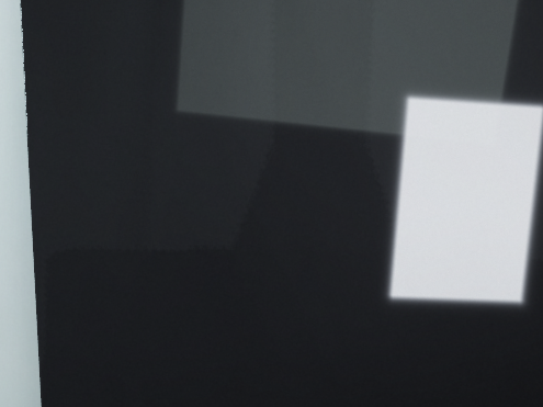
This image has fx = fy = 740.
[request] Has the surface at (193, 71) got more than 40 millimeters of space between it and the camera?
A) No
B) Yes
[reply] B) Yes
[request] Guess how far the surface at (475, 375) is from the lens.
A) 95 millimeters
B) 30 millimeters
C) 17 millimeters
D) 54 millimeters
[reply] A) 95 millimeters
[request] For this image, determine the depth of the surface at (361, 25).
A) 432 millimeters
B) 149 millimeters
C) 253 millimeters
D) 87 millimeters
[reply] D) 87 millimeters
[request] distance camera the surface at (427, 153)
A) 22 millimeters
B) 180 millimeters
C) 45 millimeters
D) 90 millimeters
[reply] D) 90 millimeters
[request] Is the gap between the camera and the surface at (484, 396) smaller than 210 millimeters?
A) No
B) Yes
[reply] B) Yes
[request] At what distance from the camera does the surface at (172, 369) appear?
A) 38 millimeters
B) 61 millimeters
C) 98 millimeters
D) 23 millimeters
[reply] C) 98 millimeters
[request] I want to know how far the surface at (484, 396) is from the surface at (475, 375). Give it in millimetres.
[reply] 3 millimeters
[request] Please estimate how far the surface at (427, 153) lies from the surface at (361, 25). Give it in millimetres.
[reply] 17 millimeters
